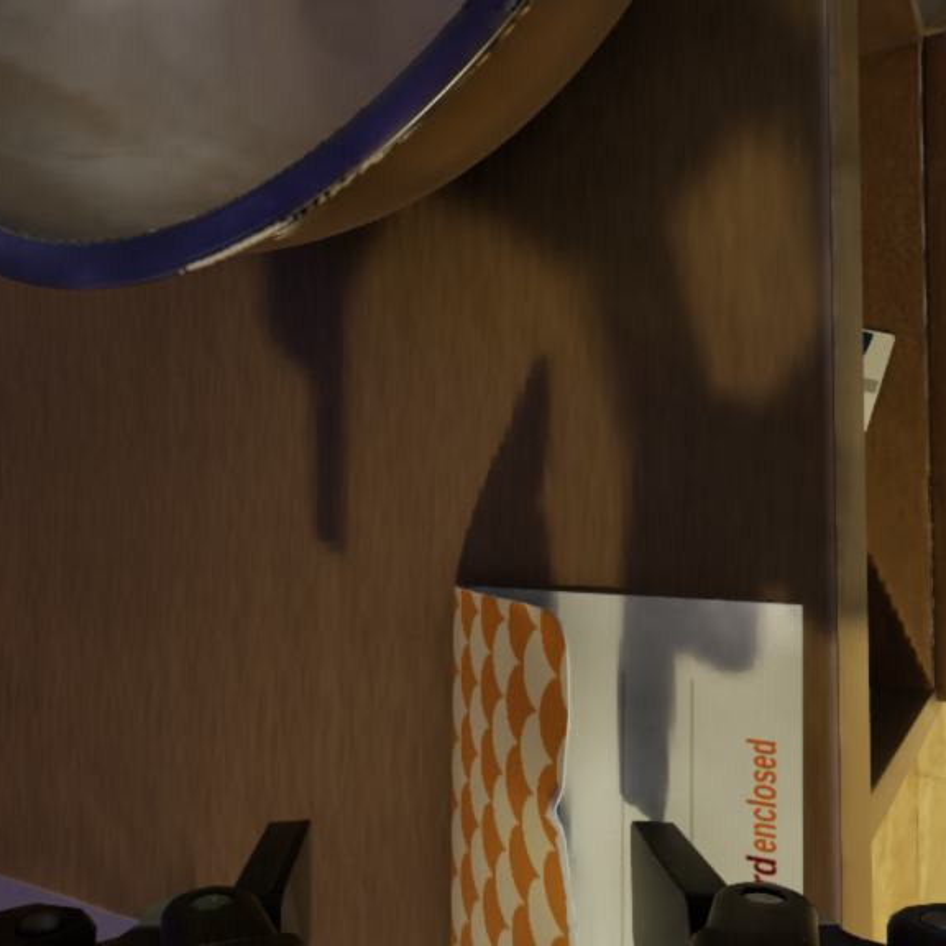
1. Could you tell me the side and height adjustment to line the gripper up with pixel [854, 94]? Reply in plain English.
Correction is 0.075 meters to the right and 0.144 meters up.
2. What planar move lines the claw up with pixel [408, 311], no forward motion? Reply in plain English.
You'd go 0.012 meters to the left and 0.107 meters up.
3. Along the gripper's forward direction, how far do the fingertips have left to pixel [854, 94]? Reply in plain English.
Pixel [854, 94] is 0.014 meters ahead.
